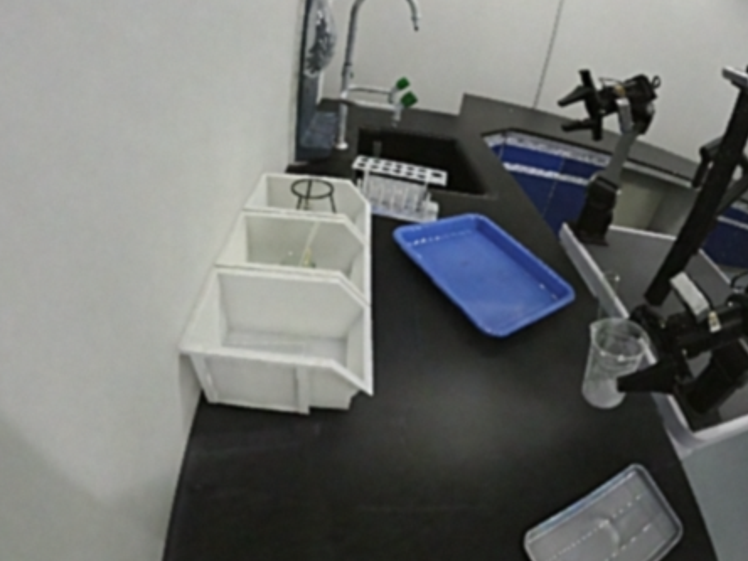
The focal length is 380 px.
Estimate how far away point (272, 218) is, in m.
0.643
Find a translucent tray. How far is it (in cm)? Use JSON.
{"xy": [619, 548], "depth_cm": 35.0}
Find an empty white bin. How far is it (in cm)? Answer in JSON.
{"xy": [270, 331], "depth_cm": 58.1}
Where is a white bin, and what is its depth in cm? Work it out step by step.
Position in the image: (339, 255)
Edge pixels: (230, 230), (370, 266)
Size in pixels = √((370 - 230)² + (266 - 230)²) = 145 px
Actual size ≈ 24.4 cm
Depth = focal length × actual size / size in pixels = 380 × 24.4 / 145 = 63.9 cm
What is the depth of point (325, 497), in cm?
39.3
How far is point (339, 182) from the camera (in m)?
0.786
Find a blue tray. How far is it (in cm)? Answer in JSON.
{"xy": [464, 248], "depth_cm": 86.3}
